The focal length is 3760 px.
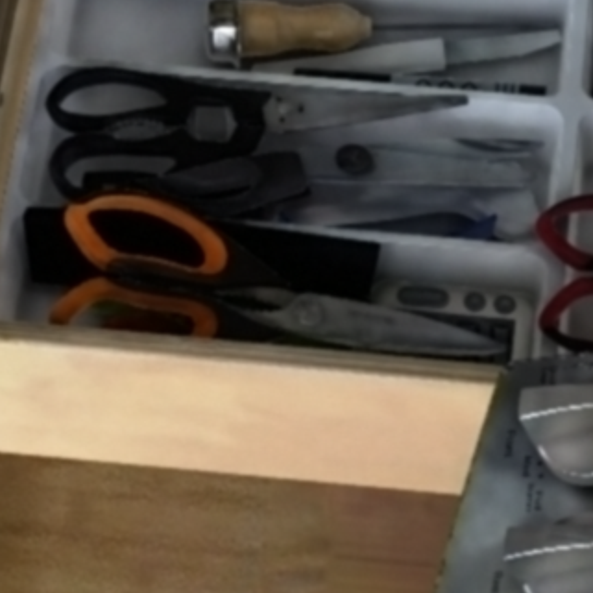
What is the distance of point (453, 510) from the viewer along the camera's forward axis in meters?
2.682

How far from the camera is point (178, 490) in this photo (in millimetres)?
2693

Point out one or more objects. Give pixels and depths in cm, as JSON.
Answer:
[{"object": "black handled scissors", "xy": [93, 137], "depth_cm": 187.9}]

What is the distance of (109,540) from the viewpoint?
2671 mm

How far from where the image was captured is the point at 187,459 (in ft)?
6.015

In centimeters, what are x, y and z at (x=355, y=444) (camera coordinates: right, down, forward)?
(2.8, 7.1, 180.5)

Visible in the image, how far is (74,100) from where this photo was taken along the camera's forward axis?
1.937 meters

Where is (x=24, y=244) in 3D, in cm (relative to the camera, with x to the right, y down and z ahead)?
(-13.6, -2.6, 188.1)

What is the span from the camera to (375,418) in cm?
178.5

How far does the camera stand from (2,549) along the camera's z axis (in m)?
2.667

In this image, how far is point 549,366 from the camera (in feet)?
5.477
